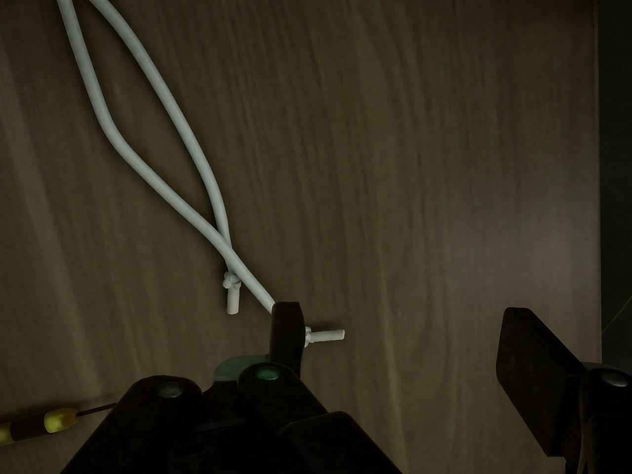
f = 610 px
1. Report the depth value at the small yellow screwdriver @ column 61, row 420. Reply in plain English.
The estimated depth of the small yellow screwdriver @ column 61, row 420 from the camera is 33.9 cm.
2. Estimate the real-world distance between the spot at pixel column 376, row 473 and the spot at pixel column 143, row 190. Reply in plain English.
The spot at pixel column 376, row 473 and the spot at pixel column 143, row 190 are 25.2 cm apart.
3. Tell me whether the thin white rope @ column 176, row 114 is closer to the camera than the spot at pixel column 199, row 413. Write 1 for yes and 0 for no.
0
